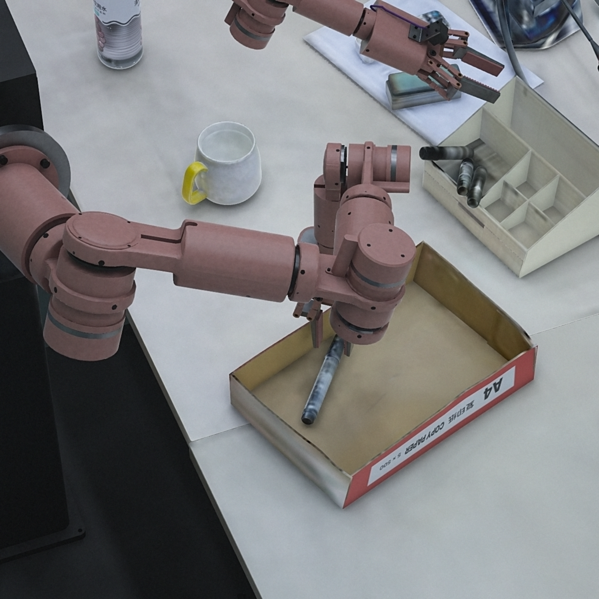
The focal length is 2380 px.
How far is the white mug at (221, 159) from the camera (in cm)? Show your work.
True size ≈ 11.5 cm
Edges: (221, 204), (222, 121)
Size in the image = √((222 - 221)² + (204 - 121)²) = 83 px
Distance from the camera = focal length · true size / size in the image = 2380 · 11.5 / 83 = 329.8 cm
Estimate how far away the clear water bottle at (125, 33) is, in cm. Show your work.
True size ≈ 6.7 cm
Edges: (95, 35), (142, 32)
Size in the image = √((142 - 95)² + (35 - 32)²) = 47 px
Distance from the camera = focal length · true size / size in the image = 2380 · 6.7 / 47 = 339.3 cm
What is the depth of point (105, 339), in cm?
257.6
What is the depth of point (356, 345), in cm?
315.0
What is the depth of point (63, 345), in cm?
257.4
